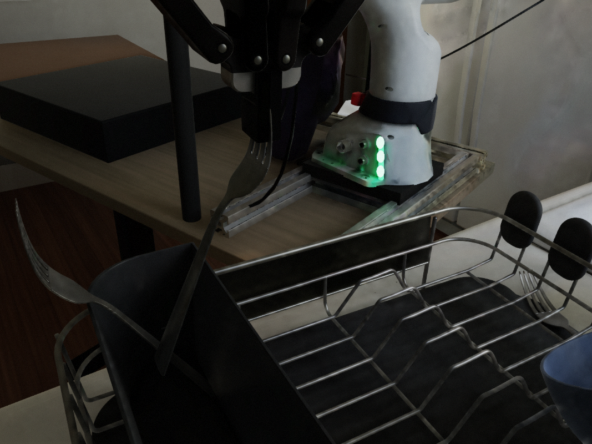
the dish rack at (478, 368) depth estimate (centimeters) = 47.5
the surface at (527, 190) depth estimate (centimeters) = 202.6
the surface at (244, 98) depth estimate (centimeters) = 28.3
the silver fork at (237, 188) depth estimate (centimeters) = 29.9
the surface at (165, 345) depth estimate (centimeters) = 32.9
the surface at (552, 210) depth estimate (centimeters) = 75.6
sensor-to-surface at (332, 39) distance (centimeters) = 27.0
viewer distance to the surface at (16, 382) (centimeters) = 169.3
